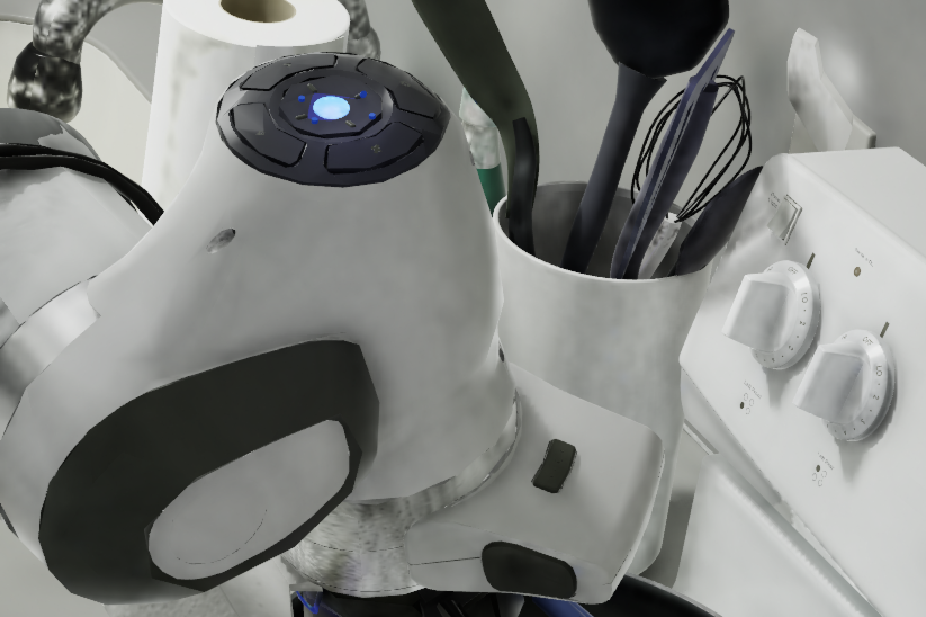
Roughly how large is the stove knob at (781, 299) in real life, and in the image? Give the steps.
True size ≈ 5.4 cm
Endpoints: (756, 361), (797, 262)
Size in the image = sqrt((797 - 756)^2 + (361 - 262)^2) = 107 px
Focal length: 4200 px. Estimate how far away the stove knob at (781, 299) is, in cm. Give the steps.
Depth = focal length * true size / size in the image = 4200 * 5.4 / 107 = 212.0 cm
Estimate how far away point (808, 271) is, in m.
2.070
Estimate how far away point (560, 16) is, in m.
2.494
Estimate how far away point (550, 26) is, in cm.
250.7
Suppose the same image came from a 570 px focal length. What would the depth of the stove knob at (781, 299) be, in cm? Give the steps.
Depth = focal length * true size / size in the image = 570 * 5.4 / 107 = 28.8 cm
